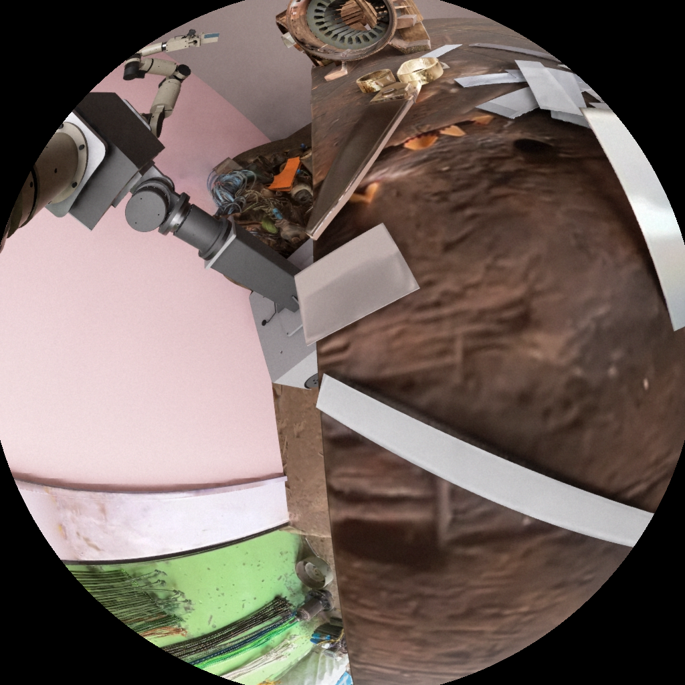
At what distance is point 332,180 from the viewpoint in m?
0.09

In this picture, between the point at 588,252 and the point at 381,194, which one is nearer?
the point at 588,252

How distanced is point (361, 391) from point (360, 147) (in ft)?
0.35

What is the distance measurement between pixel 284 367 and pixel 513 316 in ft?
2.88

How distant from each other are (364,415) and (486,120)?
0.14 meters

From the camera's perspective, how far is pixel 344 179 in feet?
0.29

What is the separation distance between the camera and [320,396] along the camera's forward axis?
7.5 centimetres

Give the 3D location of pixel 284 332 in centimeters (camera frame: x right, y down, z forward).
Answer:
(-22.5, -3.8, 93.5)

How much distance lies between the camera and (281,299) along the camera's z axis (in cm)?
83.5

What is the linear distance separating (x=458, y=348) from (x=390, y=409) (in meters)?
0.02

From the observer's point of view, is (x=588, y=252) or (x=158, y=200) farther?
(x=158, y=200)

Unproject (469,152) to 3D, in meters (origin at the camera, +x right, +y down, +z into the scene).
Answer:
(0.053, -0.079, 0.071)

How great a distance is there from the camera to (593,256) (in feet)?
0.14

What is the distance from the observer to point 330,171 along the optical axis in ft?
0.30

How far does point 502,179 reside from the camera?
0.06 metres

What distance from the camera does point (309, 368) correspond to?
3.034 ft

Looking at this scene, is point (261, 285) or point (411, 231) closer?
point (411, 231)

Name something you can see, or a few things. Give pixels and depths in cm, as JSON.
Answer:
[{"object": "light grey strip", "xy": [487, 106], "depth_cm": 6.8}, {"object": "brown motor housing", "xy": [347, 65], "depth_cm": 17.8}, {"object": "scissors", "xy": [390, 116], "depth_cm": 9.0}, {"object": "long thin white strip", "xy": [517, 496], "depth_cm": 3.9}]
